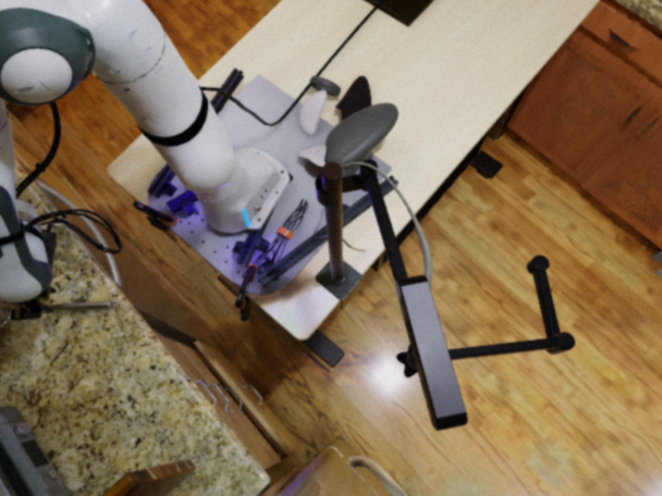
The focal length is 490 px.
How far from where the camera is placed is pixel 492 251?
81.71 inches

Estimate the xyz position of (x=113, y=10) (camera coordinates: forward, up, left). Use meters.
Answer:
(0.560, 0.272, 0.249)

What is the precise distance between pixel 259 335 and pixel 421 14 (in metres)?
1.293

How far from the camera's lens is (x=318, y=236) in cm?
112.7

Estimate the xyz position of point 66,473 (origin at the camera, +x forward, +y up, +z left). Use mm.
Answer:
(1010, -484, 566)

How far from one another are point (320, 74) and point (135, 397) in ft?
3.024

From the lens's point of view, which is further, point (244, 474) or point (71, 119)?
point (71, 119)

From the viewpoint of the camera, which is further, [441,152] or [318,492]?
[441,152]

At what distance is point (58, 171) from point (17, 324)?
3.890 ft

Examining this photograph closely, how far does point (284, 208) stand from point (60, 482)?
2.497 feet

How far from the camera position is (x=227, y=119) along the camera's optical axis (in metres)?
1.263

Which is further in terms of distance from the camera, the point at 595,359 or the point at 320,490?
the point at 595,359

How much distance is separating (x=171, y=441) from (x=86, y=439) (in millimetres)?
190

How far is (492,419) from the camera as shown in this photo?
6.077 feet

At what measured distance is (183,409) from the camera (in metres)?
1.047

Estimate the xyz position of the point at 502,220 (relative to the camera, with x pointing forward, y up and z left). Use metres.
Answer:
(2.121, 0.117, -0.728)

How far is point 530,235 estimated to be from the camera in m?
2.094

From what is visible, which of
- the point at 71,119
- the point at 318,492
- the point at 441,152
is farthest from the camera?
the point at 71,119

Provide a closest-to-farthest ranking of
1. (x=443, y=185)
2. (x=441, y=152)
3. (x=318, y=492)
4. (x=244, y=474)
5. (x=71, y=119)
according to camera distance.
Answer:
(x=318, y=492)
(x=244, y=474)
(x=441, y=152)
(x=443, y=185)
(x=71, y=119)

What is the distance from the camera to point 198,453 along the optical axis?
3.334ft

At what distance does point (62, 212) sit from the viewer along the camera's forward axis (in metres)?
0.825

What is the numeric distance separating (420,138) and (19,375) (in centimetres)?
110.2

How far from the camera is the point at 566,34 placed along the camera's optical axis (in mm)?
1317
